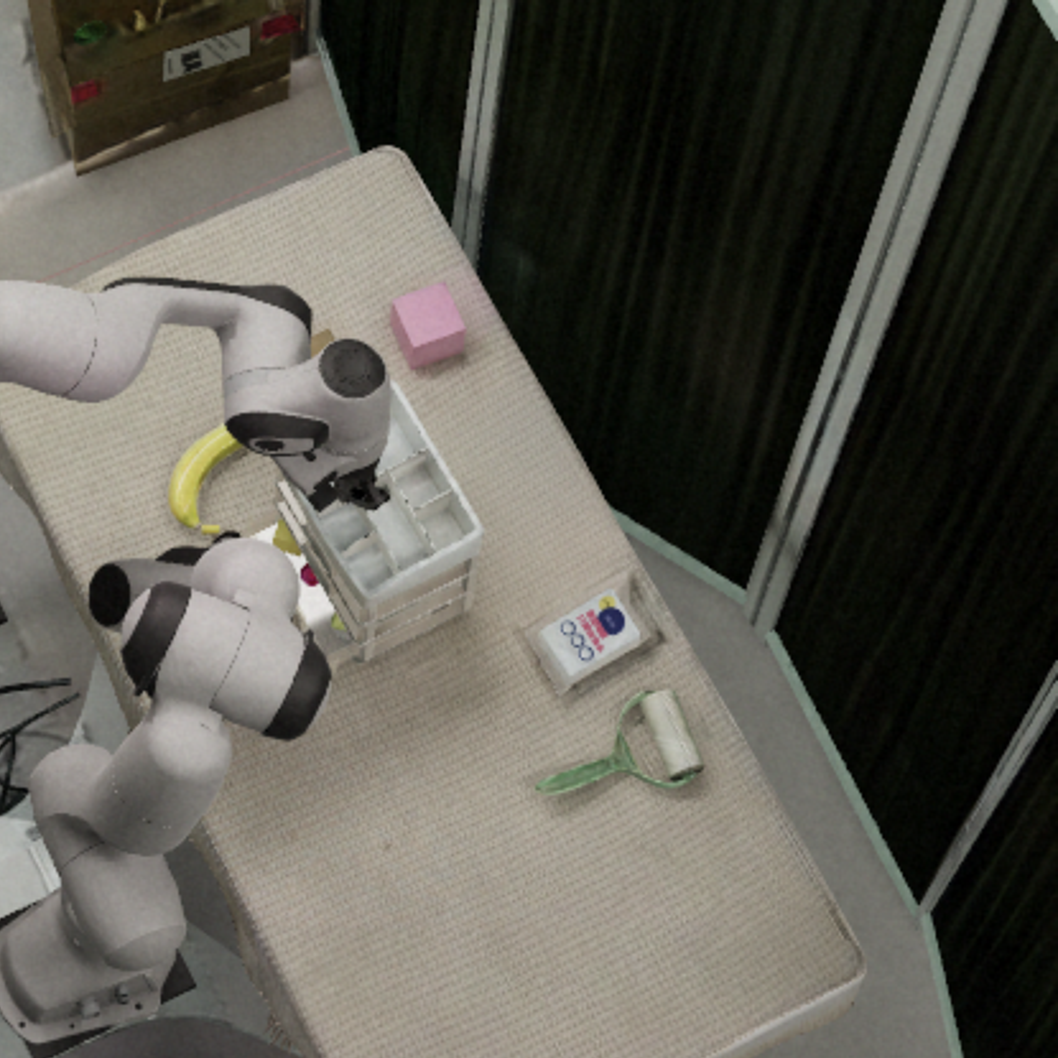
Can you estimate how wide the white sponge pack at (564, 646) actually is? 0.09 meters
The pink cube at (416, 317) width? 0.08 meters
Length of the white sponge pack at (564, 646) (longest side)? 0.13 meters
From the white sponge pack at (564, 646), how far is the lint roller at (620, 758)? 0.15 meters
